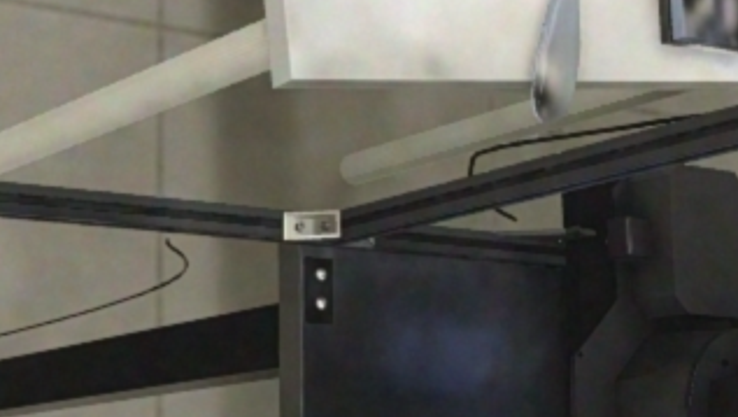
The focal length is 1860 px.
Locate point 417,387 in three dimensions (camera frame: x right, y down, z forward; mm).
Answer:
(35, 129, 1356)

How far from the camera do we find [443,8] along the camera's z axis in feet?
4.78

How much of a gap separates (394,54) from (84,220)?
0.33 metres

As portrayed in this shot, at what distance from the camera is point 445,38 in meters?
1.45

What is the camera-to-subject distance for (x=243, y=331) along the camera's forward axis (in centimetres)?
147.6

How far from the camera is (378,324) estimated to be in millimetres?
1343

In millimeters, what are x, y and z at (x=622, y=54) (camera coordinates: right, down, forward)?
(210, -128, 1569)

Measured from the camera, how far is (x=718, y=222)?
57.36 inches

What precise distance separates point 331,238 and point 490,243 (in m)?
0.17

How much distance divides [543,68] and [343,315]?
299mm

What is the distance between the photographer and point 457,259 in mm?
1398

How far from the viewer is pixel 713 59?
163.6cm

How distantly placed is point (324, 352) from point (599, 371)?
0.758 feet

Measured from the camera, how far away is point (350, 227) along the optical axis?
4.154 feet

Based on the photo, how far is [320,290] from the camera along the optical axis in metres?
1.31

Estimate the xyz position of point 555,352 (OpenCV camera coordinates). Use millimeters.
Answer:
(141, 110, 1443)

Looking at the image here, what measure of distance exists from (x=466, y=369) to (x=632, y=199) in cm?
19.6

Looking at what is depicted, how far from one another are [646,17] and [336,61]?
336mm
